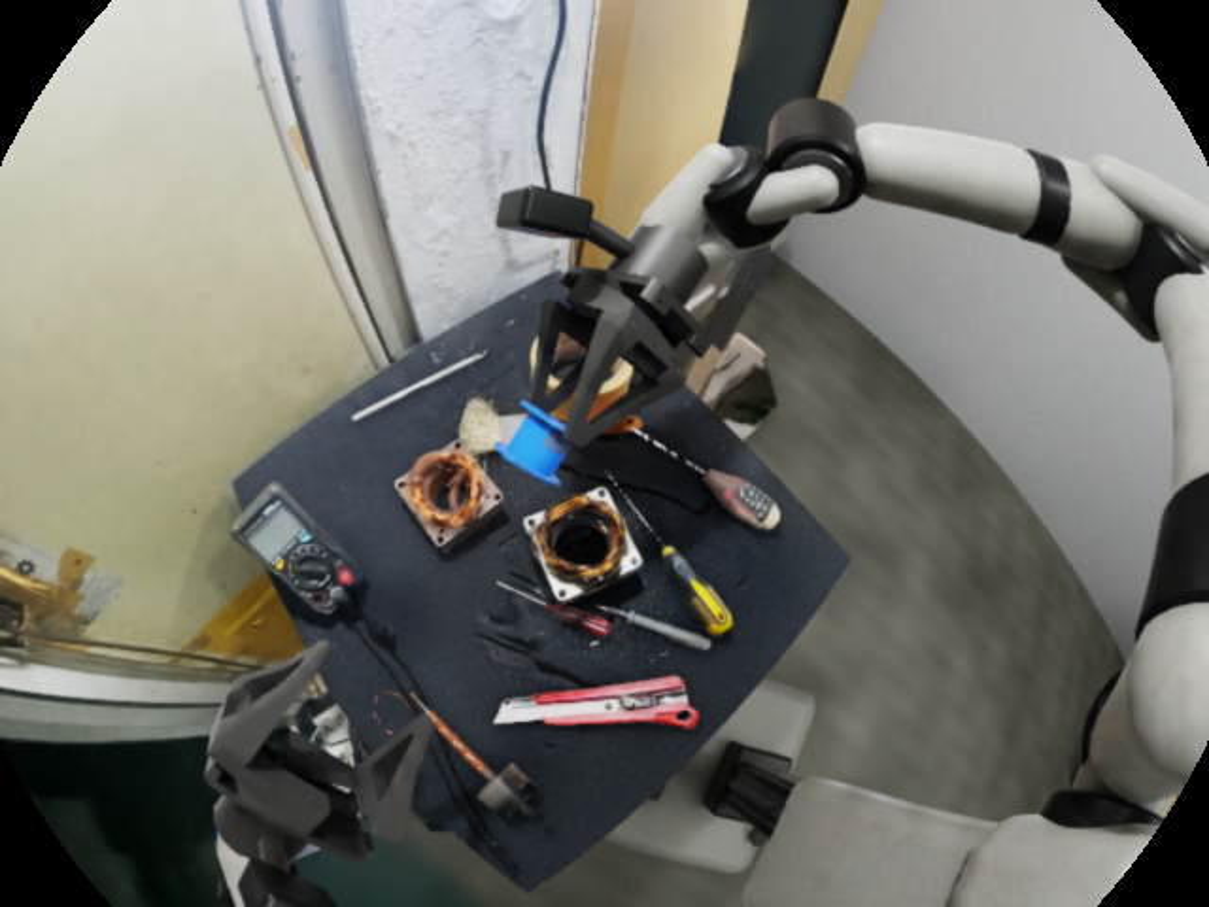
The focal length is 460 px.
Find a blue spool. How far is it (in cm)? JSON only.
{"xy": [550, 448], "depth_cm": 28.1}
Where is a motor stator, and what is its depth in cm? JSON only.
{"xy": [476, 501], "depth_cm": 38.4}
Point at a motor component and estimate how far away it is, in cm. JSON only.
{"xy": [499, 802], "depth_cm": 28.3}
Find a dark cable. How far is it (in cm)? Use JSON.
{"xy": [558, 40], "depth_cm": 30.4}
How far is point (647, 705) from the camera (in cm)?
35.4
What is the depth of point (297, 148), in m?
0.244
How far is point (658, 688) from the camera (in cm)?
36.5
